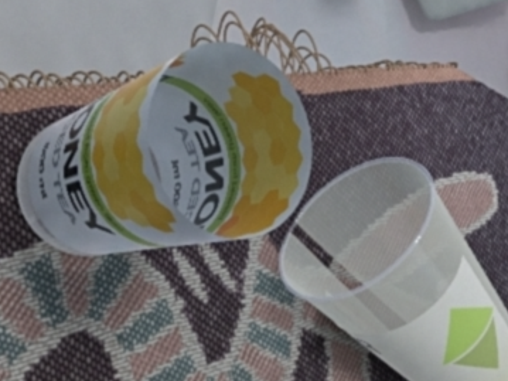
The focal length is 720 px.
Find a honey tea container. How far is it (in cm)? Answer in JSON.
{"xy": [145, 146], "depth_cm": 19.9}
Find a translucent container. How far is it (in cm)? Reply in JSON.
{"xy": [459, 344], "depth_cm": 34.6}
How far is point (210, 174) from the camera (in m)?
0.279
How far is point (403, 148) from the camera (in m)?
0.430
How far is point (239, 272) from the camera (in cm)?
35.7
